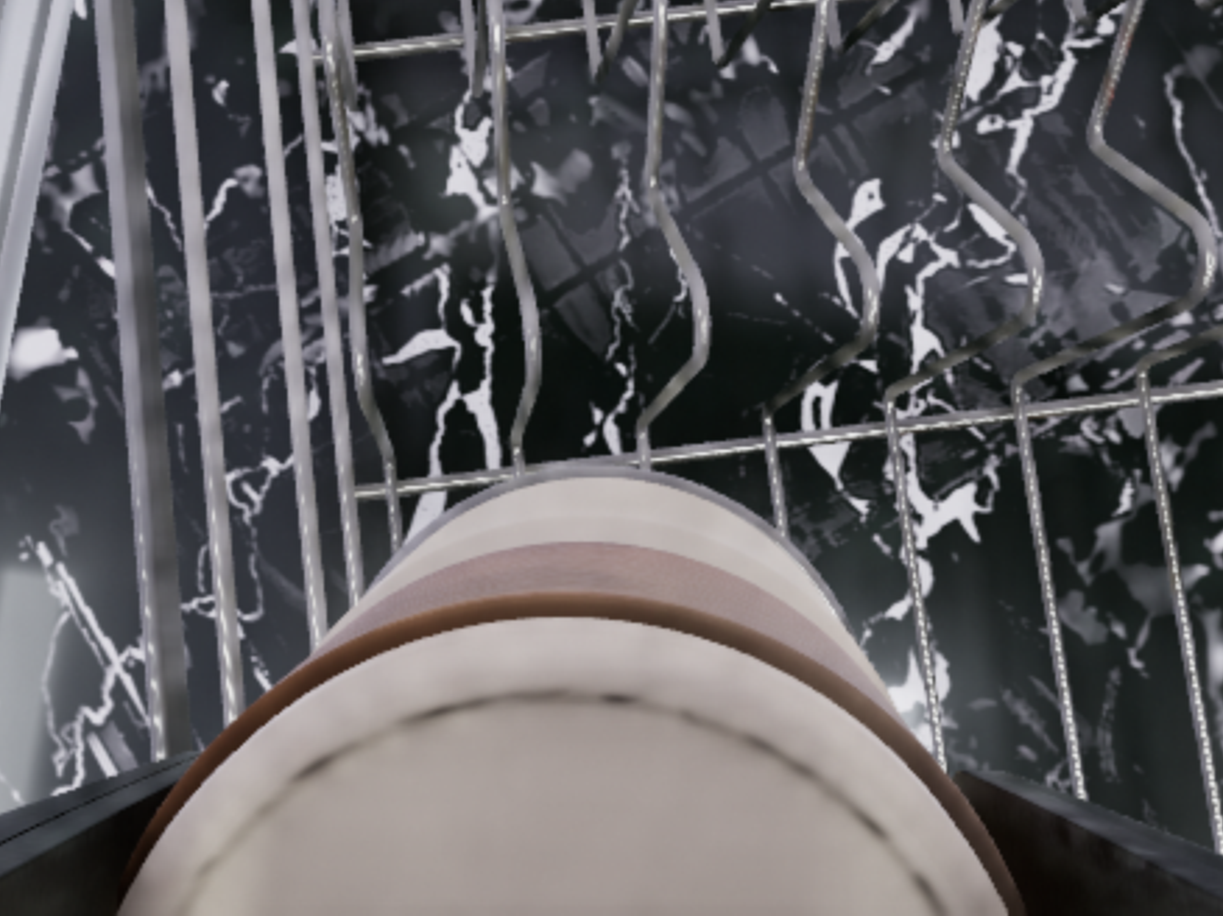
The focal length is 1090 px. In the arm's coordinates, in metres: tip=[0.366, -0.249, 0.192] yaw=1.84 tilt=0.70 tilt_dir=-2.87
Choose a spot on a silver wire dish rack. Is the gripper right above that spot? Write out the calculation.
Silver wire dish rack: pixel (342, 57)
Spot straight below the gripper: (604, 605)
Offset right in the picture ≈ -0.054 m
Offset up in the picture ≈ 0.119 m
Picture right, in the arm's axes = (cos(yaw), sin(yaw)) = (cos(1.84), sin(1.84)) = (-0.266, 0.964)
Picture up, in the arm's axes = (-sin(yaw), cos(yaw)) = (-0.964, -0.266)
Move = offset right · picture right + offset up · picture up = -0.054 · (-0.266, 0.964) + 0.119 · (-0.964, -0.266) = (-0.100, -0.084) m
New position = tip + move = (0.366, -0.249) + (-0.100, -0.084) = (0.266, -0.333) m
Distance to move = √((-0.100)² + (-0.084)²) = 0.131 m
Lined up (within 0.02 m)? 0.131 ≥ 0.02, so no
